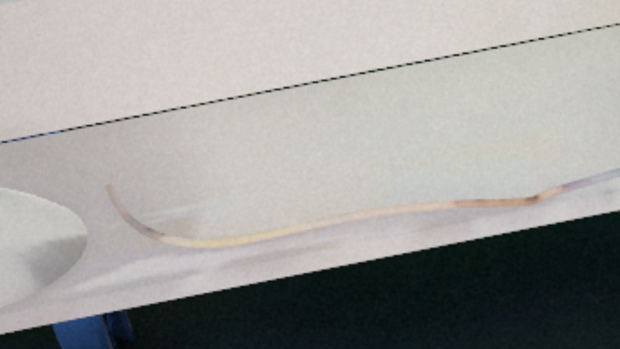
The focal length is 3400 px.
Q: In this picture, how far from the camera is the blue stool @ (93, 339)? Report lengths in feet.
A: approx. 12 feet
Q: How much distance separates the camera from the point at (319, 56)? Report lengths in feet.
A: approx. 11 feet
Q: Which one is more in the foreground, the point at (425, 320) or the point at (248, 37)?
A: the point at (248, 37)
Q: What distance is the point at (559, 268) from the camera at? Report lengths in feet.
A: approx. 14 feet
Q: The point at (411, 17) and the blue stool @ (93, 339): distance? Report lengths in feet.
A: approx. 2 feet
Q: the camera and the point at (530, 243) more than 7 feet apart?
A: yes
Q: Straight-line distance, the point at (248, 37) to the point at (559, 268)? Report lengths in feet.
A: approx. 3 feet
